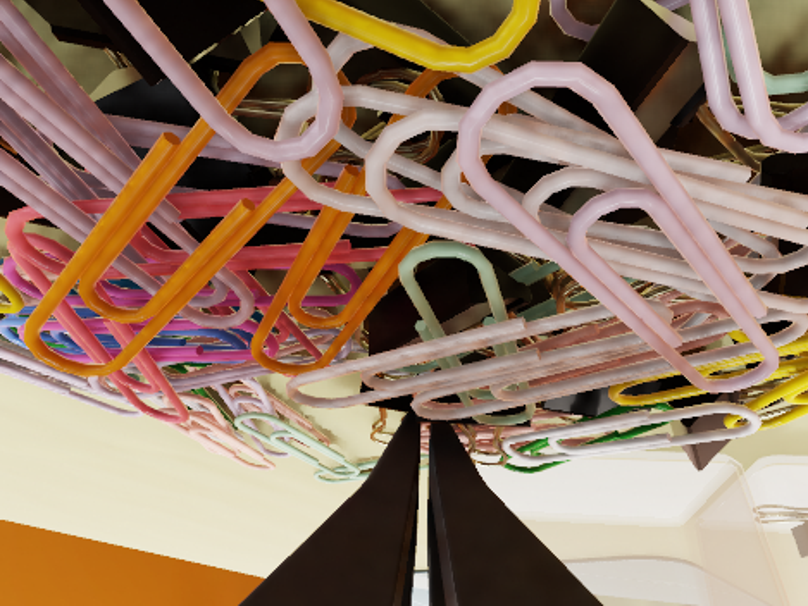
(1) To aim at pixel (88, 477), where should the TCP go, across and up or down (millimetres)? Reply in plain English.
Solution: Just 130 mm to the left and 69 mm down.
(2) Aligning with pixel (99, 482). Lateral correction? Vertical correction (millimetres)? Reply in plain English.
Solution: Correction is 129 mm to the left and 74 mm down.
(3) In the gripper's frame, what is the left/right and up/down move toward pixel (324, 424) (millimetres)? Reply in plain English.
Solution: The in-plane displacement from the gripper axis to pixel (324, 424) amounts to 27 mm to the left and 10 mm down.
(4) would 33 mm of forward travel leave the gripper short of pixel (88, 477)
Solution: yes
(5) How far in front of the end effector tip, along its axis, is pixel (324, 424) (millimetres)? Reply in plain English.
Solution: 15 mm or so.
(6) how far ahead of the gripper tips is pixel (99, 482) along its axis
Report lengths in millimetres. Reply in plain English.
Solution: Something like 56 mm.
